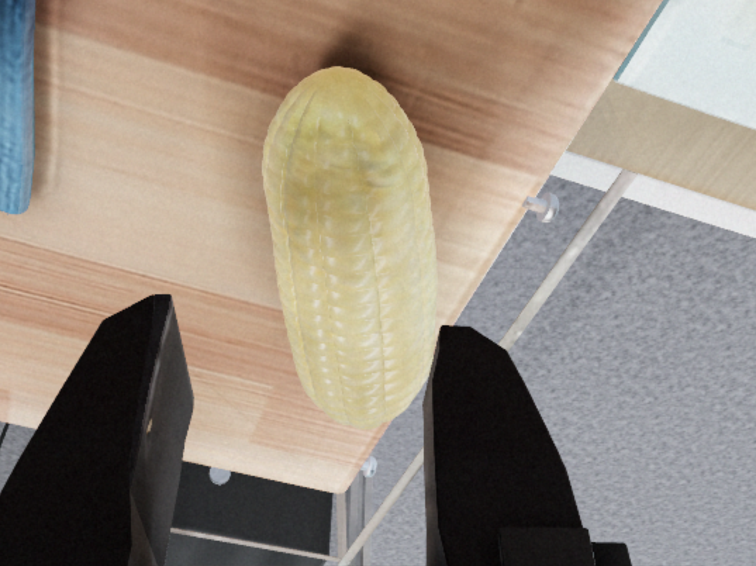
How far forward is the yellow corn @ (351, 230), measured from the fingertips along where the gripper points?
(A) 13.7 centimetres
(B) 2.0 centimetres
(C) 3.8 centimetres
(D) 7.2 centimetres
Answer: B
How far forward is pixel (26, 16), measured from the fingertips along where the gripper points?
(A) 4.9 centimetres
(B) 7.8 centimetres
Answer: A
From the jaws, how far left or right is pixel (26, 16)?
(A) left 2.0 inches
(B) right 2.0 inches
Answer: A
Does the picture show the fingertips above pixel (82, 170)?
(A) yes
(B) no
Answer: B
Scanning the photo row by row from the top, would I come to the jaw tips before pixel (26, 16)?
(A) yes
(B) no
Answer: B
